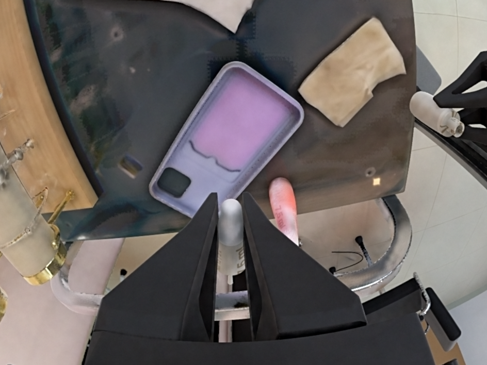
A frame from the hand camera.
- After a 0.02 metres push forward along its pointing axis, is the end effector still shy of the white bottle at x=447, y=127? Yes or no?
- yes
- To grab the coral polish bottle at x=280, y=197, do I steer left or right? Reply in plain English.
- For alignment with the coral polish bottle at x=280, y=197, the direction of travel is right.
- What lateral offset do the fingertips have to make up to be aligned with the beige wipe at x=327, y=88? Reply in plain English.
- Centering the tool tip on the beige wipe at x=327, y=88 calls for a sideways translation of 0.078 metres right.
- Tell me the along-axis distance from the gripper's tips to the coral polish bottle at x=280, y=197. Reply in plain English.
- Only counting the approach direction, the coral polish bottle at x=280, y=197 is forward of the fingertip plane by 0.073 metres.
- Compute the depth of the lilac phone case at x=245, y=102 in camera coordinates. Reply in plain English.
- The lilac phone case at x=245, y=102 has a depth from the camera of 0.202 metres.
